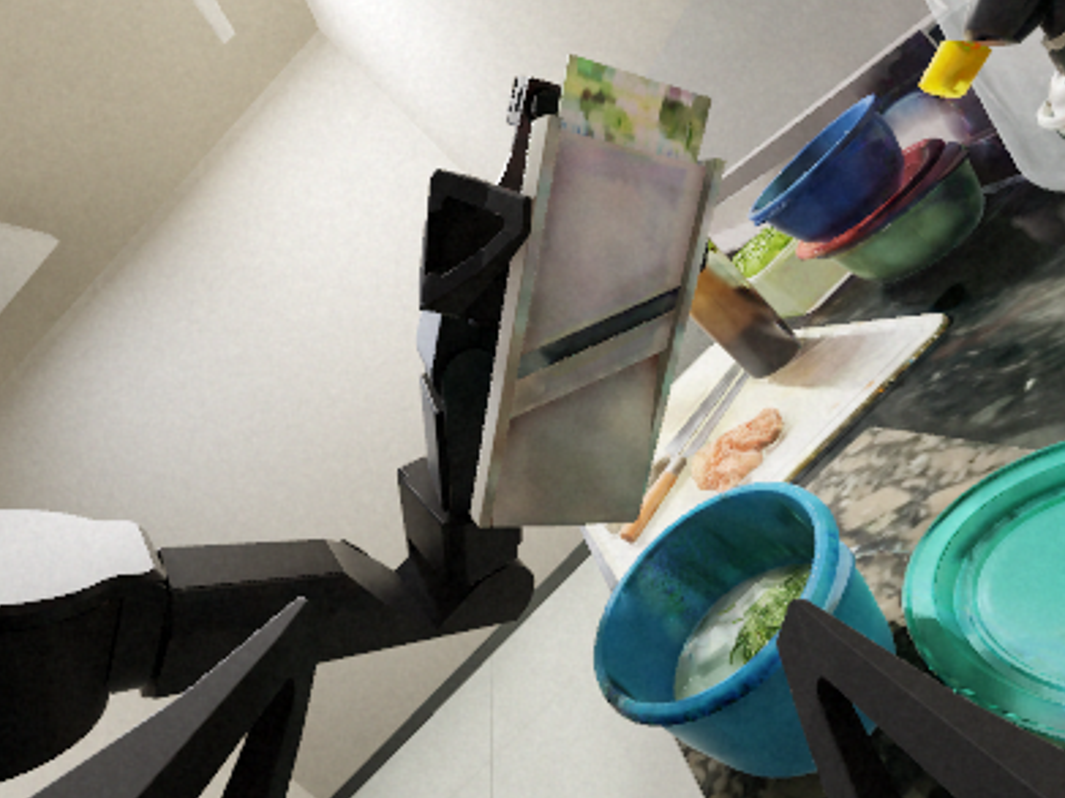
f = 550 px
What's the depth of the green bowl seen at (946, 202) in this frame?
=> Roughly 23.5 in.
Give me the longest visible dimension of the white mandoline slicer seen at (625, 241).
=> Roughly 7.6 in.
